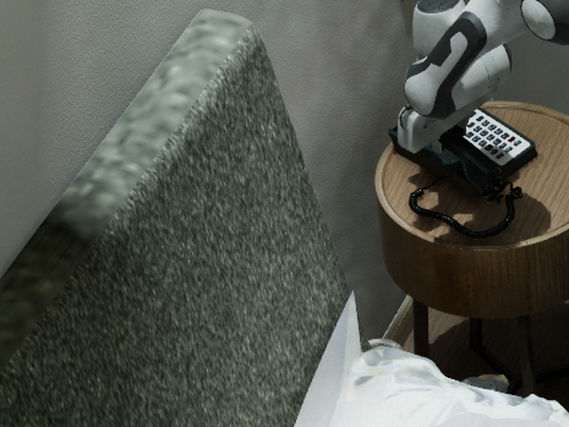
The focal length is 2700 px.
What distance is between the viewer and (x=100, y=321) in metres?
3.606

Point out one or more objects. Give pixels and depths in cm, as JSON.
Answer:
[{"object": "black coiled phone cord", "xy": [447, 219], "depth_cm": 448.7}, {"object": "black phone handset", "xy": [474, 158], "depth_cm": 442.9}]

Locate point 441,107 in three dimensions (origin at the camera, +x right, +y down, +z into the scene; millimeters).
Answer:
(243, -165, 4198)

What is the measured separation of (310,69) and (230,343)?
68.9 centimetres

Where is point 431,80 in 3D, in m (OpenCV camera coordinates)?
(0.227, -0.206, 4.176)

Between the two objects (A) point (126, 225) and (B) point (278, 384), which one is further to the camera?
(B) point (278, 384)

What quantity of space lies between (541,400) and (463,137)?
1.646 ft

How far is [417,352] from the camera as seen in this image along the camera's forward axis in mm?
4716

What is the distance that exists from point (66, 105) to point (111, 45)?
13.9 centimetres

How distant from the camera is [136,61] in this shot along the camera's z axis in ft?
12.579

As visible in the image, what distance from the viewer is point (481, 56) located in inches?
166.26

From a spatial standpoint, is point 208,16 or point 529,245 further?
point 529,245

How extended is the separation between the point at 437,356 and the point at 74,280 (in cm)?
160.8

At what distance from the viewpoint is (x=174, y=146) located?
12.343ft

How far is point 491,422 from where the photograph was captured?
13.471 feet

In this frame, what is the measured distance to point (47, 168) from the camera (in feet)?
11.947

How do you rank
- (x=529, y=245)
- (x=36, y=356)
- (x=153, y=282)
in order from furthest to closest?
(x=529, y=245) → (x=153, y=282) → (x=36, y=356)

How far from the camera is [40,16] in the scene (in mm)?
3546
